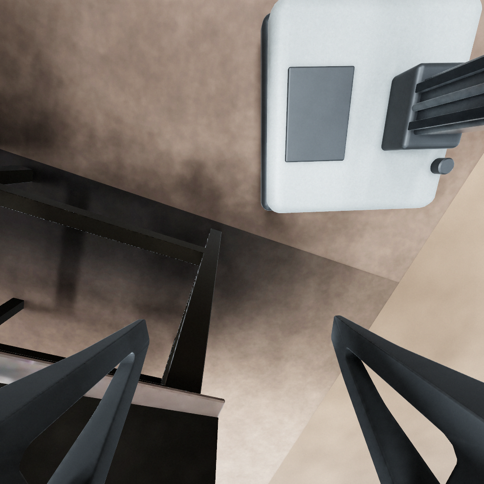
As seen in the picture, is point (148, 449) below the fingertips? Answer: Yes
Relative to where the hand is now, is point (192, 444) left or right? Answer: Left
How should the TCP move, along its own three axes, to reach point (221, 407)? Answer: Left by 17 mm, down by 130 mm and forward by 48 mm
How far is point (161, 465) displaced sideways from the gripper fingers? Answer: Left by 56 mm
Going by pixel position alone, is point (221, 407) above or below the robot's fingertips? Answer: Below
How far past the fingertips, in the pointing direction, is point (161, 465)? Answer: 7 mm
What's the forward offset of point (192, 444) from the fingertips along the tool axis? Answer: 23 mm
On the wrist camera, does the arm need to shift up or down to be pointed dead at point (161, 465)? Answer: Down
